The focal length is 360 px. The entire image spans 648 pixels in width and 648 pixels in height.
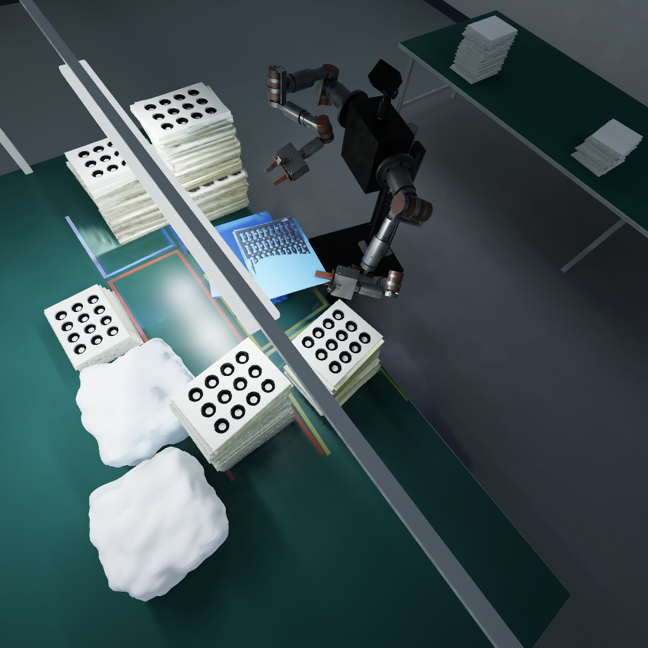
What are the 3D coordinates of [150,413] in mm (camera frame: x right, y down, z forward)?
(-637, 329, 1312)

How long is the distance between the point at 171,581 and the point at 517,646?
3.269 feet

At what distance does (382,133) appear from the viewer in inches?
59.20

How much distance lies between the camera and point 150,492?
3.863 ft

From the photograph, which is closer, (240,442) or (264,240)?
(240,442)

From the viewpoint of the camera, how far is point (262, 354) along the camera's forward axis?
1.27 m

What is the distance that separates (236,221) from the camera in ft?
5.42

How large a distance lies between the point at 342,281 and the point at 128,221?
119.4 cm

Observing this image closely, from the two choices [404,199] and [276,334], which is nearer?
[276,334]

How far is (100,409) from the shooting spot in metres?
1.30

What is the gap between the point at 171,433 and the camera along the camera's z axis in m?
1.33

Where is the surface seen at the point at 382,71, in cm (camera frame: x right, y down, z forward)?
(22.1, -95.4, 134.8)

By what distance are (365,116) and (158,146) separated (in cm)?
87.9

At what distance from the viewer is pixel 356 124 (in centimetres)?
159.0

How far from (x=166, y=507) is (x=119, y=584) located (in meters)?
0.23

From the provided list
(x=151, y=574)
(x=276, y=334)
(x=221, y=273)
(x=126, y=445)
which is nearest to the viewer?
(x=276, y=334)

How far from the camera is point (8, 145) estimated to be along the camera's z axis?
1848 mm
